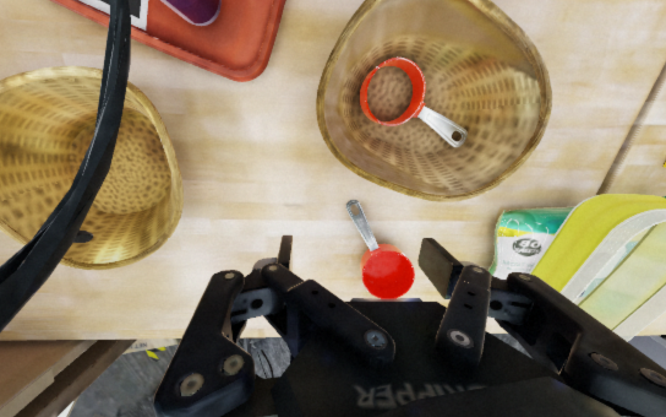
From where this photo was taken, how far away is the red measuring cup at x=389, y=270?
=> 36.3 cm.
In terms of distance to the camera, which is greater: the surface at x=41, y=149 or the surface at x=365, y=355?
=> The surface at x=41, y=149.
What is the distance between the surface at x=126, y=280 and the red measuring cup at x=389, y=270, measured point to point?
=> 40.2 cm.
